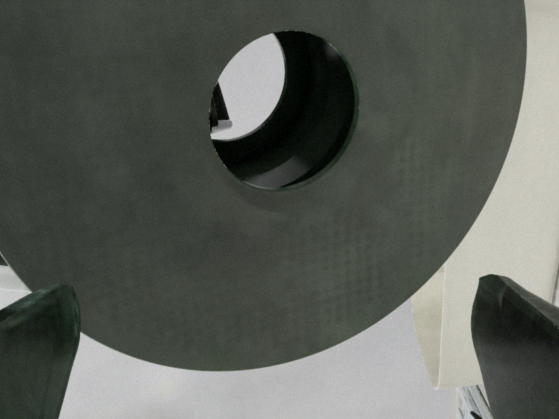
the depth at point (x=476, y=278)? Answer in a sentence.
Answer: The camera's distance to point (x=476, y=278) comes out to 45.7 cm.
is point (x=418, y=77) more distant from the lens than point (x=2, y=367)
Yes or no?
Answer: Yes.
Please tell me the depth of point (x=147, y=125) as seen from the camera. Answer in a sentence.
Answer: The distance between the lens and point (x=147, y=125) is 20.3 cm.
I want to know how far point (x=147, y=364) is from the camera. Answer in a sentence.
Answer: The distance between the lens and point (x=147, y=364) is 85.2 cm.
Point (x=237, y=222) — depth? Answer in a sentence.
Answer: The estimated depth of point (x=237, y=222) from the camera is 22.7 cm.
Is the camera more than 170 cm away from point (x=438, y=393)? Yes or no?
Answer: No.
What is the distance between point (x=2, y=367) and point (x=418, y=77), measured point to point? Answer in a sentence.
Answer: Point (x=2, y=367) and point (x=418, y=77) are 17.2 cm apart.
